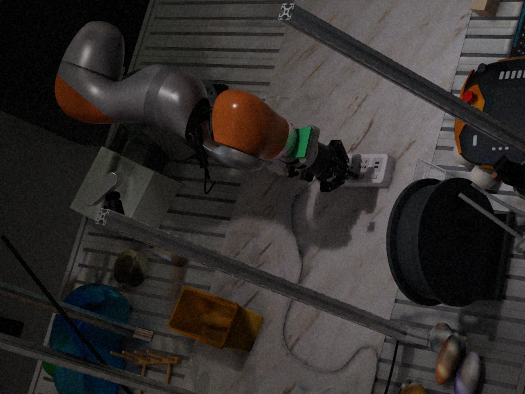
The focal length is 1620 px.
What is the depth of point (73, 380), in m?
4.06
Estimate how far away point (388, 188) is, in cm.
374.2
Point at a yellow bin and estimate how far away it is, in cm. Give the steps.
Position in the image: (226, 326)
Endpoints: (207, 344), (224, 299)
Span in pixels = sqrt((224 - 207)^2 + (344 - 299)^2) = 48 px
Real span: about 11.3 cm
Distance from the camera = focal length * real span / span in pixels = 1620 * 11.3 / 48 = 381.4 cm
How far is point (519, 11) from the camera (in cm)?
365.8
